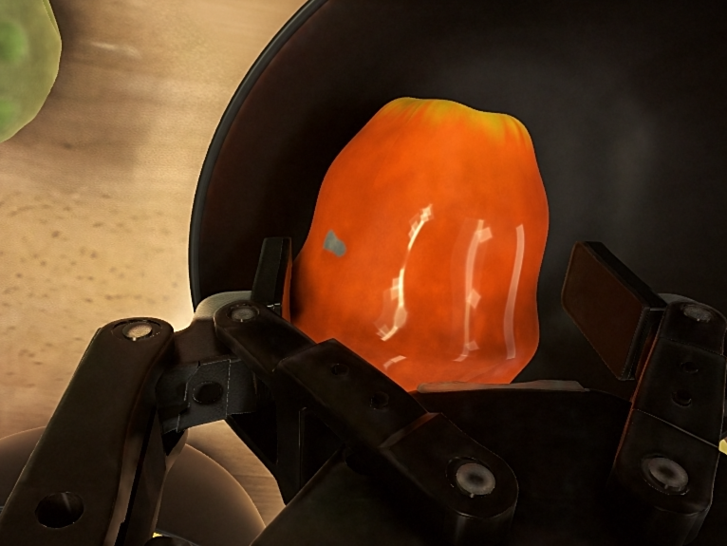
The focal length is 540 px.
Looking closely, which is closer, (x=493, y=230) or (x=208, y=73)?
(x=493, y=230)

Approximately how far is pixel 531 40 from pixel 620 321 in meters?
0.088

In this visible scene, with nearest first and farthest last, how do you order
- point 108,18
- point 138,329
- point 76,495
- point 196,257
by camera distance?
1. point 76,495
2. point 138,329
3. point 196,257
4. point 108,18

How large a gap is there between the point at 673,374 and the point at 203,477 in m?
0.167

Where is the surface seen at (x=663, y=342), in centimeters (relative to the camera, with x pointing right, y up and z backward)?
(5.5, -1.3, -9.8)

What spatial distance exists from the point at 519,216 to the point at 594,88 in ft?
0.233

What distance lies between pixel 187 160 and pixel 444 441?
13.9 cm

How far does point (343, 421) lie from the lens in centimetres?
7.8

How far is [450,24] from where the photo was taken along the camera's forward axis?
0.501 ft

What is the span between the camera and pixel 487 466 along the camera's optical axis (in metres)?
0.070

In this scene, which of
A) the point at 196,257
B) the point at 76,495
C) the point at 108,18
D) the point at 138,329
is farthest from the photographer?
the point at 108,18

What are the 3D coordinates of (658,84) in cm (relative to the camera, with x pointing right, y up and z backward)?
(8.9, 5.7, -16.1)

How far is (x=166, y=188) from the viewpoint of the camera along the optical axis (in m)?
0.181

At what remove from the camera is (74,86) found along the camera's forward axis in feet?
0.540

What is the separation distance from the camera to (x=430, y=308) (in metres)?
0.124

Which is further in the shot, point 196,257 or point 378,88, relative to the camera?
point 378,88

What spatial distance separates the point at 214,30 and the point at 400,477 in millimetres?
142

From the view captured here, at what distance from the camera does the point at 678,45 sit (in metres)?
0.147

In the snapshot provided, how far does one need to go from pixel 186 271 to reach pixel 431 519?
15.1cm

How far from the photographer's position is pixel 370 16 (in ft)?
0.435

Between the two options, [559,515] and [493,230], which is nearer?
[559,515]

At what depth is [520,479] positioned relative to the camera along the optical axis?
0.251 feet

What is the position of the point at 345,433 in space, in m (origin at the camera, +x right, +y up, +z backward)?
(-0.003, -0.023, -0.078)
